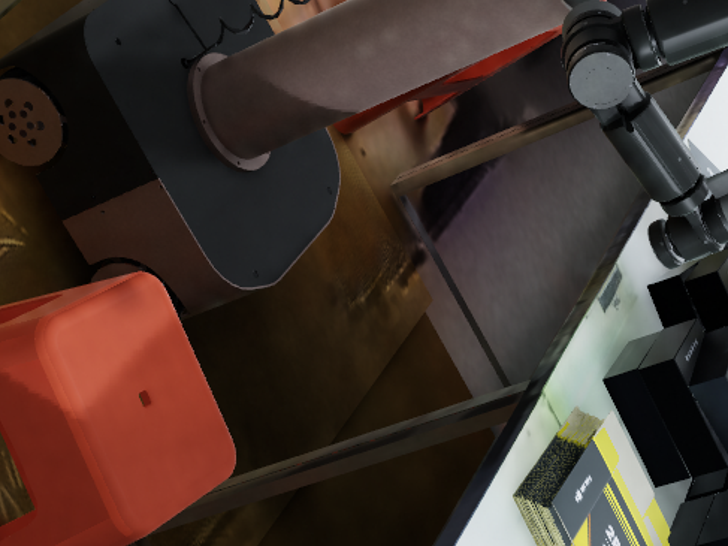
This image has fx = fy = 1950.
- Is the red plastic stool at (x=39, y=374) nearer to the point the photo was taken from than the surface at (x=141, y=187)?
- yes
- For this image, determine the depth of the surface at (x=36, y=353).
- 7.0 ft
- How far from the camera would you say the surface at (x=582, y=461) is?
- 7.8 ft
